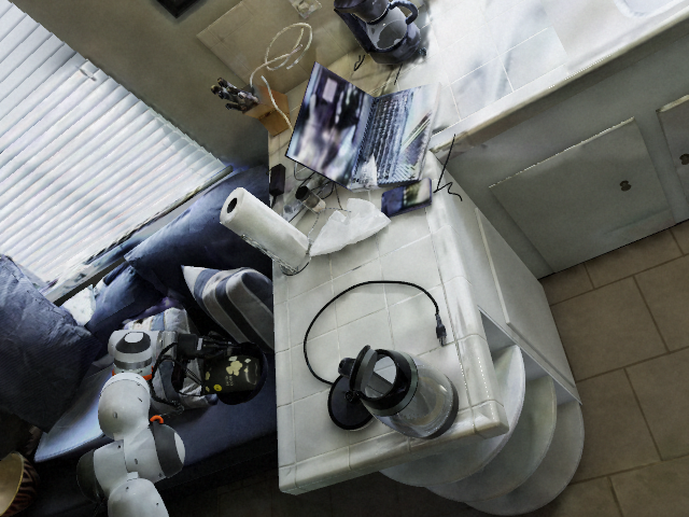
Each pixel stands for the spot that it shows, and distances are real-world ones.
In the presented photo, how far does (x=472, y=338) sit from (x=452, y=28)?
3.313 ft

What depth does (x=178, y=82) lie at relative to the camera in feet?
6.990

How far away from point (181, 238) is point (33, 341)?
82.0 cm

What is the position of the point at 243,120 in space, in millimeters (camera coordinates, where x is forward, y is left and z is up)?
(2297, 385, 529)

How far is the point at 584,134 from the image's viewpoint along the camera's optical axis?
166.6cm

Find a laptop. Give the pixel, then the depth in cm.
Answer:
(397, 126), 173.2 cm

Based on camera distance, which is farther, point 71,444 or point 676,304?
point 71,444

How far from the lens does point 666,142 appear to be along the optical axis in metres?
1.712

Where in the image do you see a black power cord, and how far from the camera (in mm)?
(440,329), 1345 mm

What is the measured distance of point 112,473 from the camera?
1.218 metres

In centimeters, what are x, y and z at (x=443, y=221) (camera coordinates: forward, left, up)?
(150.5, -24.7, 9.3)

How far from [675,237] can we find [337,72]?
1.306 m

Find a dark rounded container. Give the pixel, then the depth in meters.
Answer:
(236, 399), 1.688 meters

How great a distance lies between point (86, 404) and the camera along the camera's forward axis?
8.569ft

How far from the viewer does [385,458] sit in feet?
4.297

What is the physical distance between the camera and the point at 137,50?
201.1cm

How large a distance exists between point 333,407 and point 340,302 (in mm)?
289

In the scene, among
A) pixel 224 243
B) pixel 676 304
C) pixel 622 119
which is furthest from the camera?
pixel 224 243

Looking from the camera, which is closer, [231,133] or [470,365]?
[470,365]

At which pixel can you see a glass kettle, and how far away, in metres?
[398, 382], 1.129 metres

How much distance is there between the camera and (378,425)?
135.8 cm
